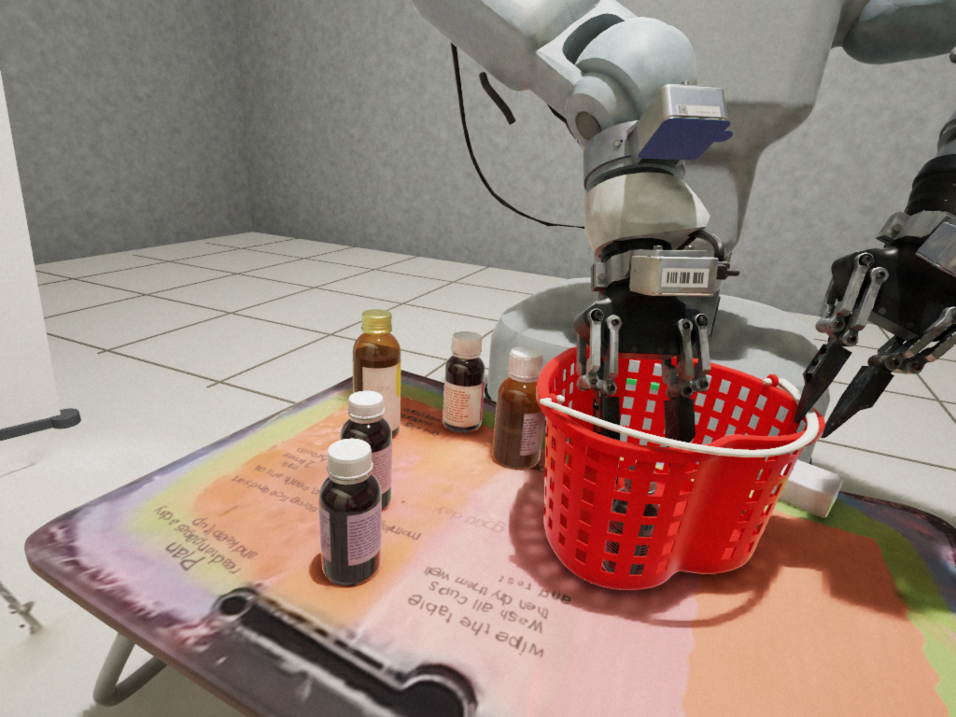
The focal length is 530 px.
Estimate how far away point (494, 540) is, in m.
0.424
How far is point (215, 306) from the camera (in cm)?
180.5
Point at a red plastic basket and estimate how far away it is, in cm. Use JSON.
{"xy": [731, 466], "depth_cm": 35.7}
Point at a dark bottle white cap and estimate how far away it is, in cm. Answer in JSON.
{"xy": [463, 404], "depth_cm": 56.9}
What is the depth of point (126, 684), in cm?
54.7
